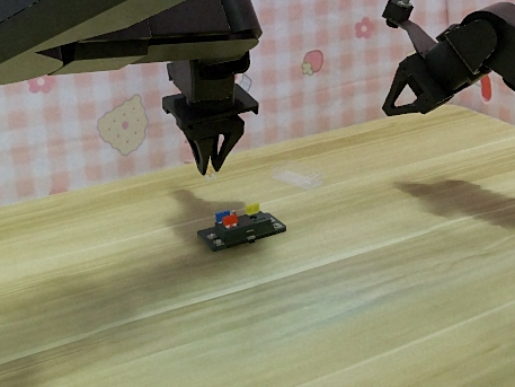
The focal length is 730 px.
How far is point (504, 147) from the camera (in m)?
1.08
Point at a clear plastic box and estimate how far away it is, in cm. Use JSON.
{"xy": [284, 168], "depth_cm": 104.7}
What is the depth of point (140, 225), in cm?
91.4
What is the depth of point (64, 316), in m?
0.73
